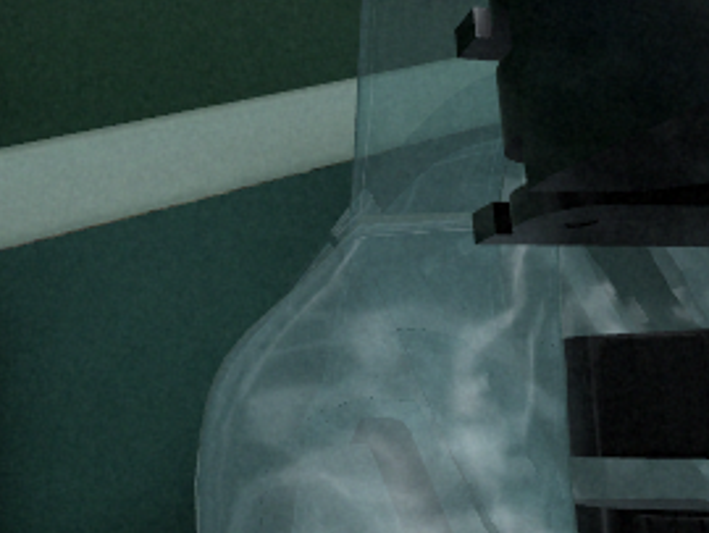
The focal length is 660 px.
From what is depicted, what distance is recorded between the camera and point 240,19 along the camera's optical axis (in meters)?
0.271

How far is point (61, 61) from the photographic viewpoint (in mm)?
232

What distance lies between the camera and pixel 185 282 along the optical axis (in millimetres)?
167

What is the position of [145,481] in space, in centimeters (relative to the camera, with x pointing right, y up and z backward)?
(-4.3, -4.4, -13.1)

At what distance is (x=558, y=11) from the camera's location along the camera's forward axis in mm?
52

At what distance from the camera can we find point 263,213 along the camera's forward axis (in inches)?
7.40

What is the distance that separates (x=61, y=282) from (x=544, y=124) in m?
0.139

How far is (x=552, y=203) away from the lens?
0.059 meters

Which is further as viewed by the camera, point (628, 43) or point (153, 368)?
point (153, 368)

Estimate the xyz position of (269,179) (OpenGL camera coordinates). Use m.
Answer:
(-0.026, 0.026, -0.197)

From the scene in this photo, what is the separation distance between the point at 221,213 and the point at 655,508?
0.418ft

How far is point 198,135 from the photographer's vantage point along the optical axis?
206 millimetres

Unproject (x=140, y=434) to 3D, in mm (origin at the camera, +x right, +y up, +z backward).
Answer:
(-46, -36, -137)

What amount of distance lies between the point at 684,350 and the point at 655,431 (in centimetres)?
1.5

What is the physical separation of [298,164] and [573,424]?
0.115 metres

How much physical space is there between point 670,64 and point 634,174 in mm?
12

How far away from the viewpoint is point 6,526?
0.120m

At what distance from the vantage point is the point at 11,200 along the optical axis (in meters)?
0.174

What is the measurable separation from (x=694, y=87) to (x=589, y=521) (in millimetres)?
85

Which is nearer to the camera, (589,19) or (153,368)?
(589,19)
